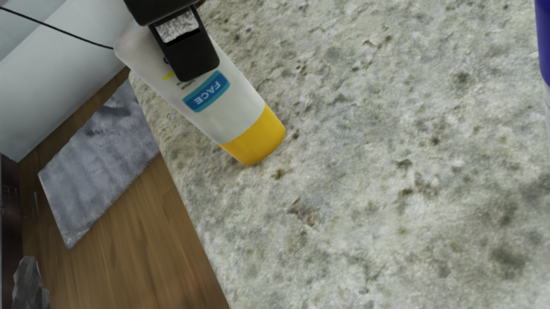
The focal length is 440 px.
**How far does the camera sit from pixel column 403, row 14 in m? No need to be exact.**
approx. 0.29 m

**How far does the camera sit from pixel column 151, row 156 in m? No need to be exact.**
approx. 1.79 m

**How far does the camera sit from pixel column 378, row 58 in m? No need to be exact.**
approx. 0.28 m

